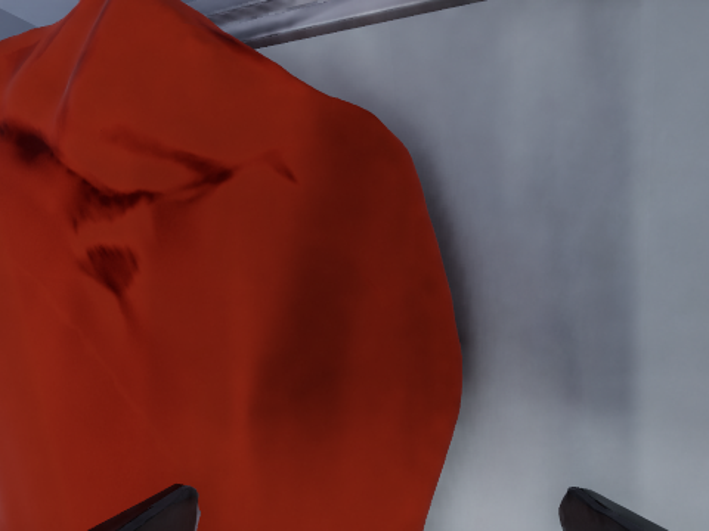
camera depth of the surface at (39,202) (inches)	6.4
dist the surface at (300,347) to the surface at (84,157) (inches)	3.7
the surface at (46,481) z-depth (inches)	6.2
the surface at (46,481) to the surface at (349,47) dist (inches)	7.4
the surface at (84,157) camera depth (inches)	5.9
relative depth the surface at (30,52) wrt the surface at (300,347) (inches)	1.5
